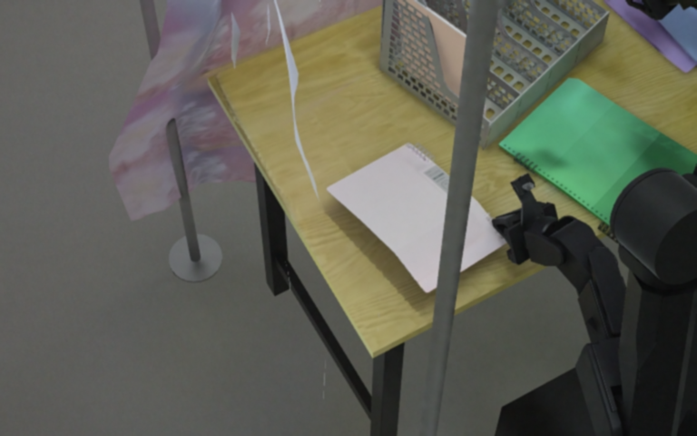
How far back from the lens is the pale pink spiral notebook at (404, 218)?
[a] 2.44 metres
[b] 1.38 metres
[a]
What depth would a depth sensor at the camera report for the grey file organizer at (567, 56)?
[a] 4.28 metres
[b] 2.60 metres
[b]
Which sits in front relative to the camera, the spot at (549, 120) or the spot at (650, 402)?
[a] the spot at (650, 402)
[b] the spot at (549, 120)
[a]
